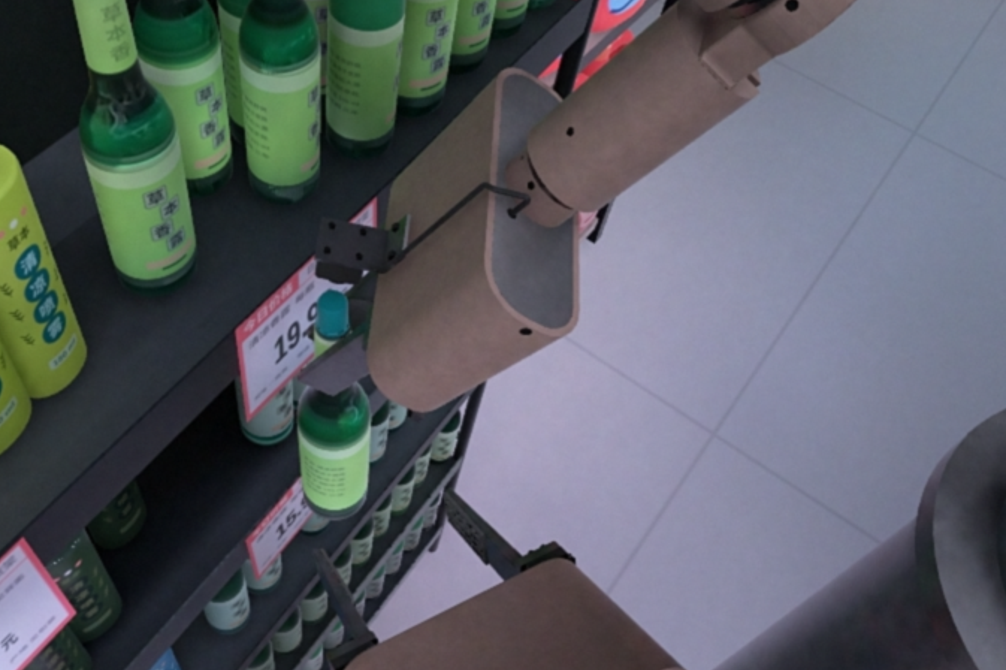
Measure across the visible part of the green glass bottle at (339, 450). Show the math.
Real size ≈ 4.7 cm
Endpoints: (299, 450), (368, 450)
Size in the image = 368 - 299 = 69 px
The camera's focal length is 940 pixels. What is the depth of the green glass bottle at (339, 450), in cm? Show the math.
Depth = focal length · real size / size in the image = 940 · 4.7 / 69 = 64.0 cm
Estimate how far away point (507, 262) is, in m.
0.395
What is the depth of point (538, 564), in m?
0.512
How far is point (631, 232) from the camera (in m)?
2.360
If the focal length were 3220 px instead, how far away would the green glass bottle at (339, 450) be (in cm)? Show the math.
Depth = focal length · real size / size in the image = 3220 · 4.7 / 69 = 219.3 cm
